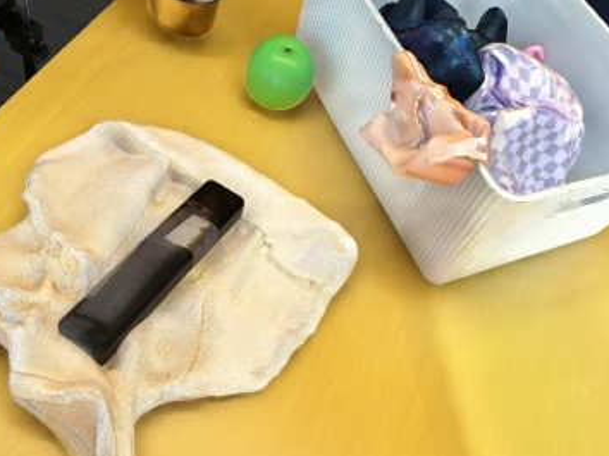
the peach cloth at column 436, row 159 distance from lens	534 millimeters
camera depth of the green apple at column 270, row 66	693 millimeters
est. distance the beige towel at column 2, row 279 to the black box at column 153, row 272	115 millimeters
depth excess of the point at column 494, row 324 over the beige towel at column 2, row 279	153 millimeters
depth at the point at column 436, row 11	659 millimeters
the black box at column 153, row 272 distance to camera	534 millimeters
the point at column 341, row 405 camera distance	561 millimeters
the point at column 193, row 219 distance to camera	581 millimeters
